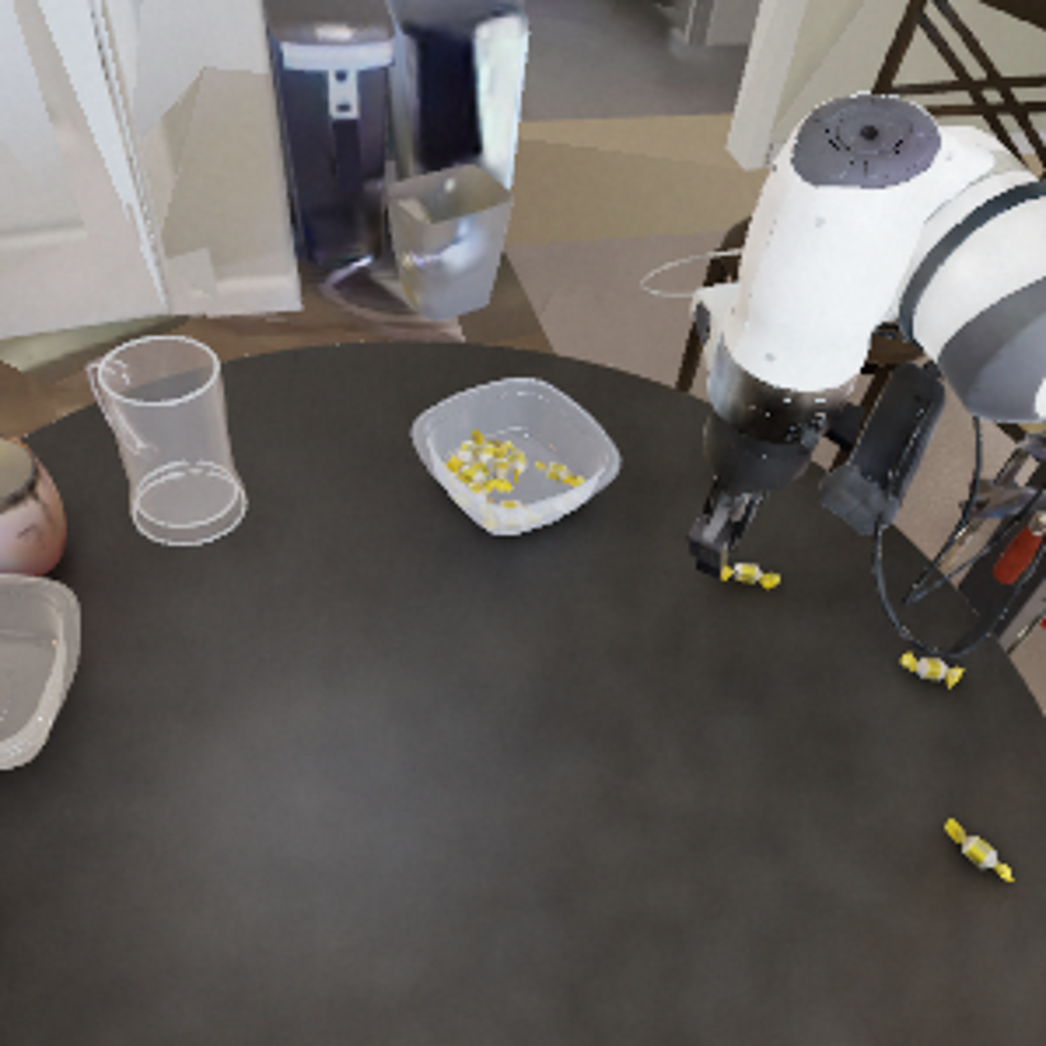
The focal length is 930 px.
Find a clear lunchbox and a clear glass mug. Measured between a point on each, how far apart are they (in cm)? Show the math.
Clear lunchbox: pixel (547, 414), depth ~ 93.7 cm
Clear glass mug: pixel (194, 484), depth ~ 78.2 cm
Difference across the image ~ 31.3 cm
Depth difference = 93.7 - 78.2 = 15.5 cm
Straight-line distance = sqrt(difference across the image**2 + depth difference**2) = sqrt(31.3**2 + 15.5**2) = 34.9 cm
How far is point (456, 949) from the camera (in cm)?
64.0
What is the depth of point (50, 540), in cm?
76.2
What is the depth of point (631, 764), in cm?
74.2
